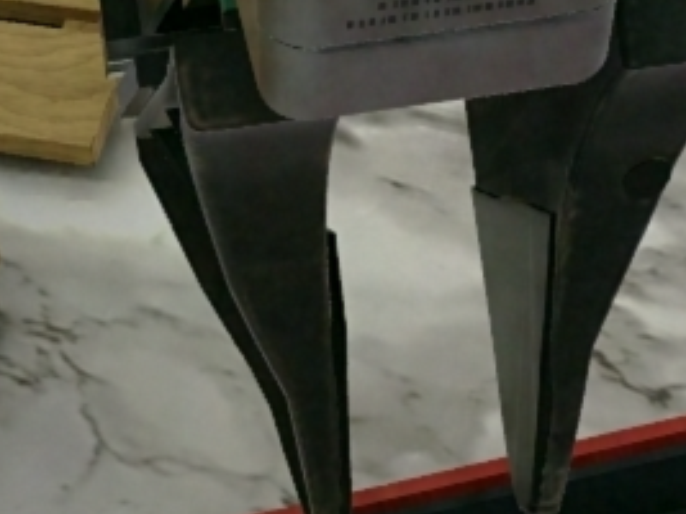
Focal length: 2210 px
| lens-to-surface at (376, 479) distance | 51 cm |
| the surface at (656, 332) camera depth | 53 cm |
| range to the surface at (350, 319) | 54 cm |
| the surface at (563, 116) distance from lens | 33 cm |
